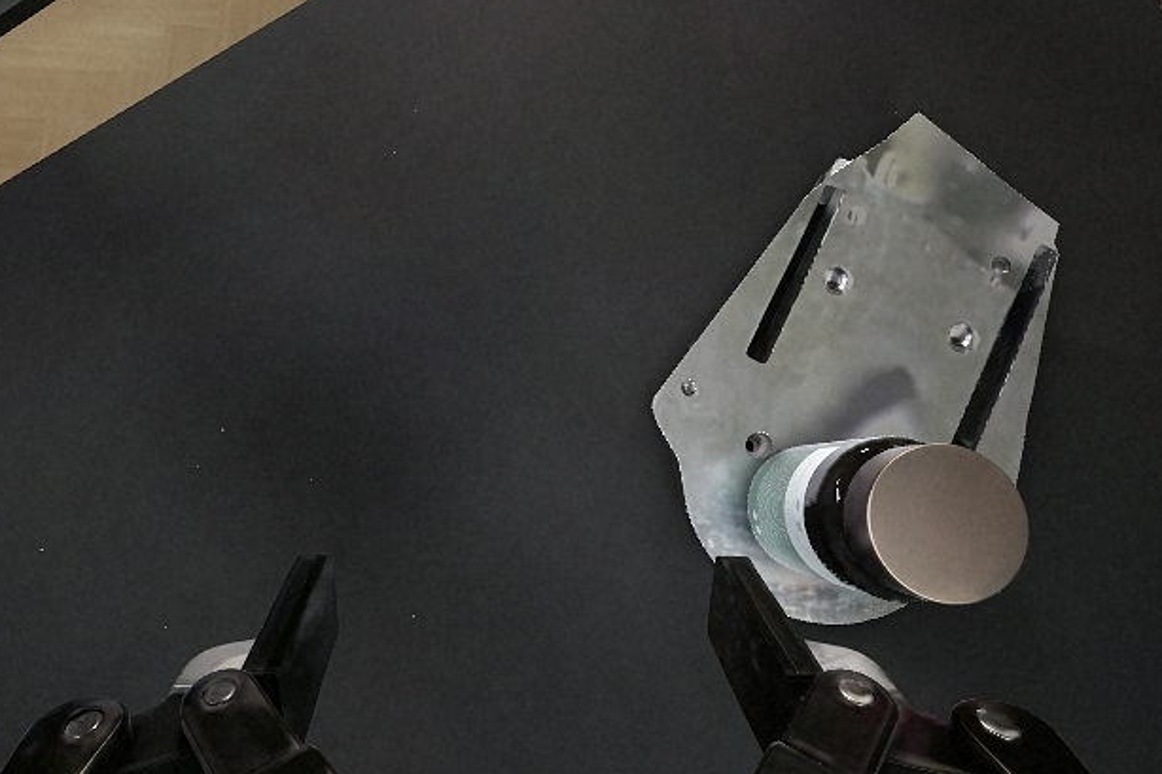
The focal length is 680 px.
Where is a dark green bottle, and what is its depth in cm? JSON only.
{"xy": [950, 492], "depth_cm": 23.6}
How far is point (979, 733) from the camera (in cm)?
10.0
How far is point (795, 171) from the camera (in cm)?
40.2
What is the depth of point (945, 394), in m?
0.356
